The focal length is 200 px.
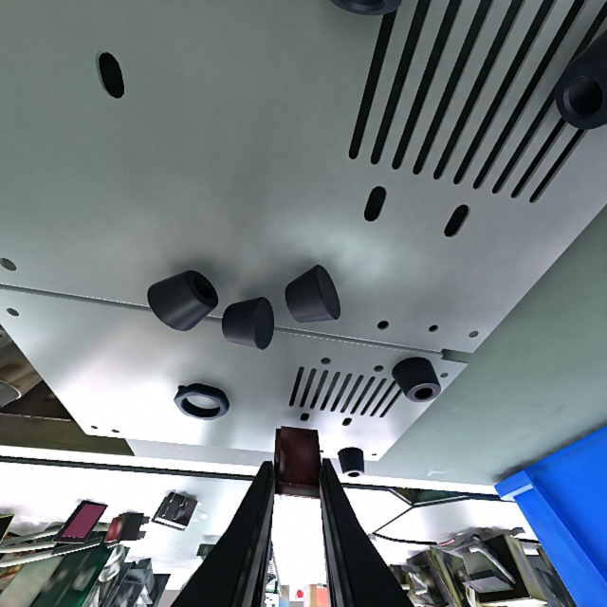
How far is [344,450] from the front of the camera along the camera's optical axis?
0.140 metres

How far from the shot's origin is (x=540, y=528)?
0.160 meters

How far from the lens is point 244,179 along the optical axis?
56 millimetres

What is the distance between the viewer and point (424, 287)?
74mm

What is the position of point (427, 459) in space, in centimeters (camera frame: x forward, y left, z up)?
(17.2, -10.4, -13.2)

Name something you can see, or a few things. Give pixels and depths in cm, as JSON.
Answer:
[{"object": "grey metal panel", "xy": [265, 97], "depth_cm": 4.8}]

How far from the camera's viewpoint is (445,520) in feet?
0.836

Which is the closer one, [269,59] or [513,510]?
[269,59]

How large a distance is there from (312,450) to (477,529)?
37.3 centimetres

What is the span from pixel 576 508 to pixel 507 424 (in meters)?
0.080

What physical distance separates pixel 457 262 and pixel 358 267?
0.033 metres

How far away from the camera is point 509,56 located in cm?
4.4

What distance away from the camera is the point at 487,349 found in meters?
0.103

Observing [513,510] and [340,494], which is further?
[513,510]

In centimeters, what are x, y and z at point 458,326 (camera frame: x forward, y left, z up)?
(8.3, -6.3, -0.9)

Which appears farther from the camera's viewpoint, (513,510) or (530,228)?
(513,510)

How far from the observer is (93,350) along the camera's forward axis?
0.303 ft

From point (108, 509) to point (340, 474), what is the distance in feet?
0.932
